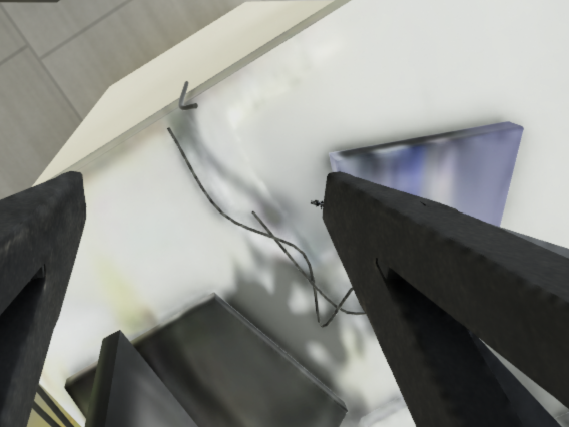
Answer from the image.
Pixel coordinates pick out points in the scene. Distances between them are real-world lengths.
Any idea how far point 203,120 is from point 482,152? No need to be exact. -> About 0.16 meters.
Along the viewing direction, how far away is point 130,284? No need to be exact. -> Looks like 0.29 meters.
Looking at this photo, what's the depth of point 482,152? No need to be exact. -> The depth is 0.29 meters.
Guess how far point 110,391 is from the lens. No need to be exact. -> Somewhere near 0.24 meters.
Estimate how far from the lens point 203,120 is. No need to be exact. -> Maybe 0.25 meters.
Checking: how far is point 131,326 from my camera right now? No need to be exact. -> Maybe 0.31 meters.
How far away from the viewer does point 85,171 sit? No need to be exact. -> It's roughly 0.25 meters from the lens.
